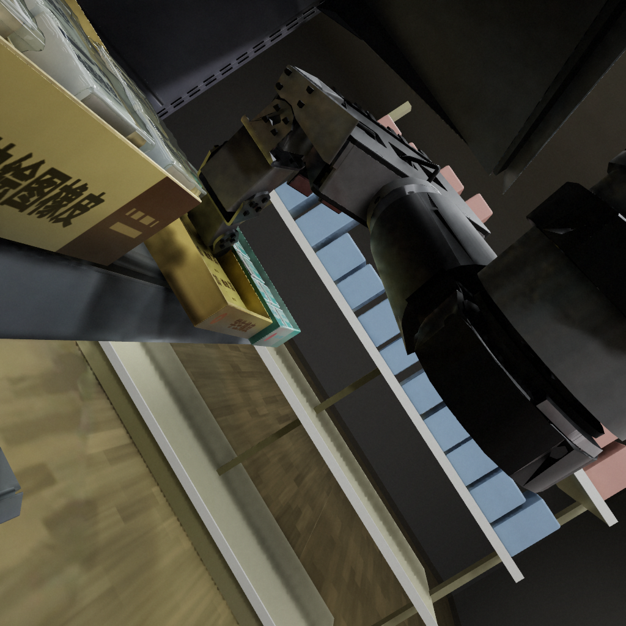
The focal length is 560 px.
The yellow tray located at 189,294 sits 30 centimeters from the camera.
The spot at 43,271 sits 20 centimeters from the camera.
The spot at 243,283 sits 43 centimeters from the camera.
The spot at 459,313 sits 17 centimeters from the camera.
